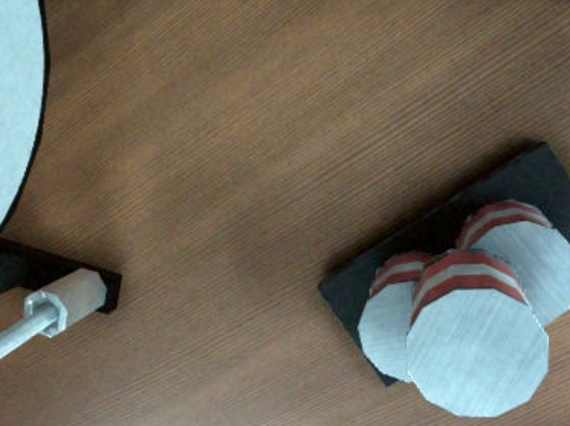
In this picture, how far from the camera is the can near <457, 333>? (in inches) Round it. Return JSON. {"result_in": 8}
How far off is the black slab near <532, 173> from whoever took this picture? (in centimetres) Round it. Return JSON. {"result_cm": 29}
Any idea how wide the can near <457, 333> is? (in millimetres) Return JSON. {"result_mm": 40}
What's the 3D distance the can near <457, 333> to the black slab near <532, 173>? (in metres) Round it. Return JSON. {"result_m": 0.12}
